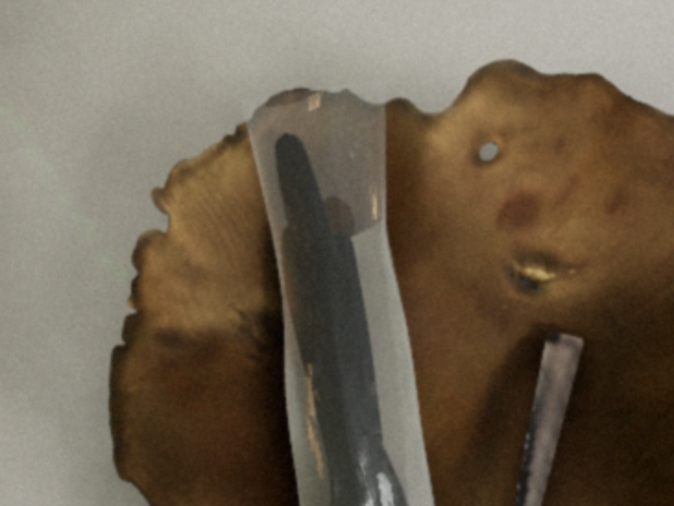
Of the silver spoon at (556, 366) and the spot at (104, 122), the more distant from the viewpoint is the spot at (104, 122).
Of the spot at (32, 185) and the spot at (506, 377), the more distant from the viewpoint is the spot at (32, 185).
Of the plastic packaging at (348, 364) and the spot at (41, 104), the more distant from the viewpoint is the spot at (41, 104).
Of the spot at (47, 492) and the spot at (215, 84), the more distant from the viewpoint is the spot at (215, 84).
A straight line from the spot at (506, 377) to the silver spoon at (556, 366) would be 2 cm long.
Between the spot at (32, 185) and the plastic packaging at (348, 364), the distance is 23 cm.
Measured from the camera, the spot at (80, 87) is 29 cm away.
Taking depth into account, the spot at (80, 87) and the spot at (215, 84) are 9 cm apart.
